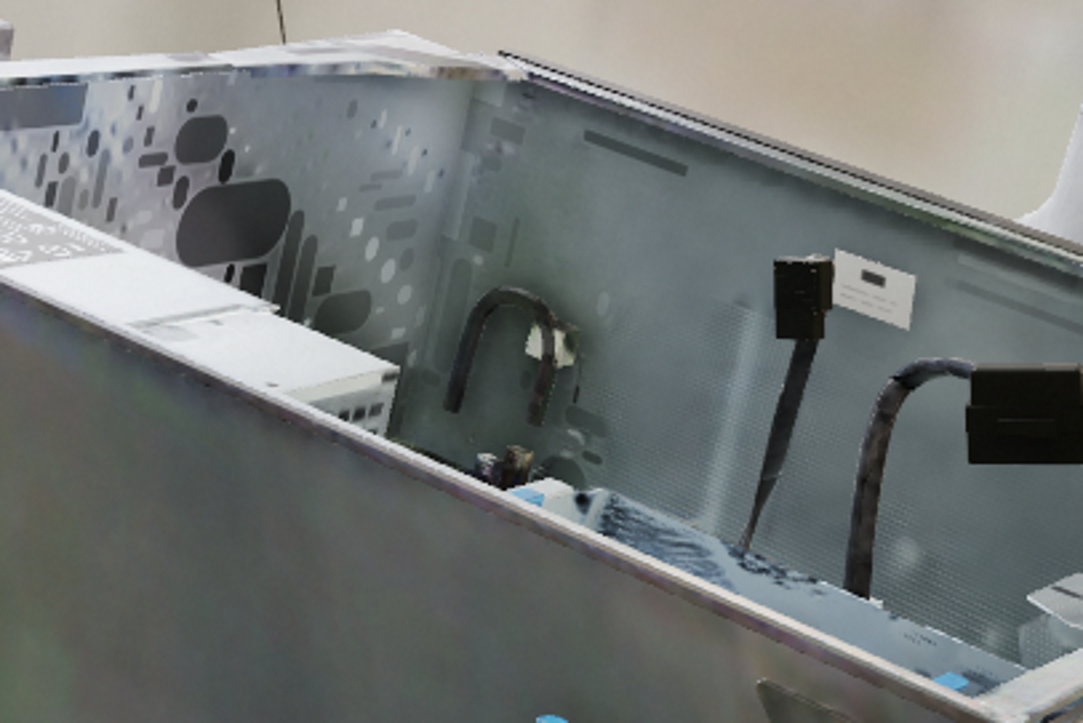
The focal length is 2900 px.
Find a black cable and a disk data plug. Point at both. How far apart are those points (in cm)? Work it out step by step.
Black cable: at (793, 385), depth: about 73.0 cm
Disk data plug: at (801, 305), depth: about 69.6 cm
Difference across the image: about 2.0 cm
Depth difference = 73.0 - 69.6 = 3.4 cm
Straight-line distance = sqrt(difference across the image^2 + depth difference^2) = sqrt(2.0^2 + 3.4^2) = 3.9 cm
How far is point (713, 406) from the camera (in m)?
1.023
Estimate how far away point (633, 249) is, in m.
1.036
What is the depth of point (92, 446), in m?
0.667
